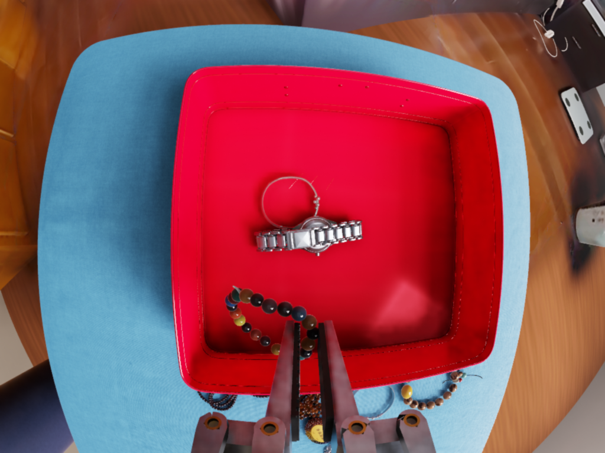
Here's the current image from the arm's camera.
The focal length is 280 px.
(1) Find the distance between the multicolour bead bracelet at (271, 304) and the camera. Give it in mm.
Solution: 136 mm
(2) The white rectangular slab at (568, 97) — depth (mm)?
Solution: 915 mm
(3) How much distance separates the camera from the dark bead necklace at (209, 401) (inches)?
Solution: 8.6 in
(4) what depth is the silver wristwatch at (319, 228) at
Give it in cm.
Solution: 22.6 cm
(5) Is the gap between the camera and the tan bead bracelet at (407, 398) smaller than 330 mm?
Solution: Yes
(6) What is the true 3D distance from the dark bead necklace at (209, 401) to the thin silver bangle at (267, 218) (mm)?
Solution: 187 mm
